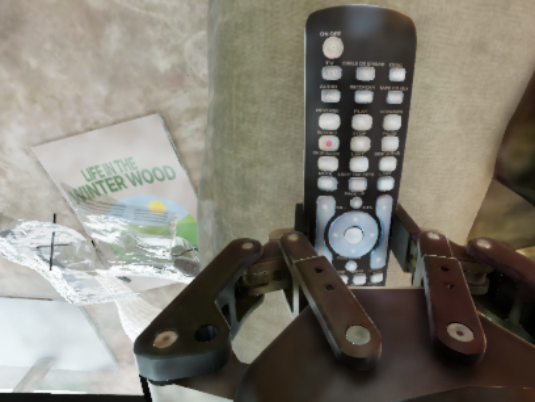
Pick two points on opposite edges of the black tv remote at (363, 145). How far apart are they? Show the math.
Actual span ≈ 4.8 cm
Opposite edges: (304, 143), (405, 147)
Span in the image = sqrt((405 - 304)^2 + (147 - 143)^2) = 101 px
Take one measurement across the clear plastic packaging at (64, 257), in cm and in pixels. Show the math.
Actual span ≈ 6.6 cm
Opposite edges: (49, 281), (81, 234)
Span in the image = sqrt((81 - 49)^2 + (281 - 234)^2) = 57 px
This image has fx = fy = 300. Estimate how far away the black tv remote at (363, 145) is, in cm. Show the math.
Distance from the camera = focal length * actual span / span in the image = 300 * 4.8 / 101 = 14.3 cm
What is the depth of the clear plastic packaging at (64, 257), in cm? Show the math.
Distance from the camera = focal length * actual span / span in the image = 300 * 6.6 / 57 = 34.7 cm
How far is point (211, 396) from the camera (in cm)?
7.2
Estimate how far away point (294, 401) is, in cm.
6.4
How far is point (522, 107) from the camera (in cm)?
22.6
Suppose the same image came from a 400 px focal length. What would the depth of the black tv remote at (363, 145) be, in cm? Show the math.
Distance from the camera = focal length * actual span / span in the image = 400 * 4.8 / 101 = 19.0 cm
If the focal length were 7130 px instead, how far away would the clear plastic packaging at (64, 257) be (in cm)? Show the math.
Distance from the camera = focal length * actual span / span in the image = 7130 * 6.6 / 57 = 825.6 cm
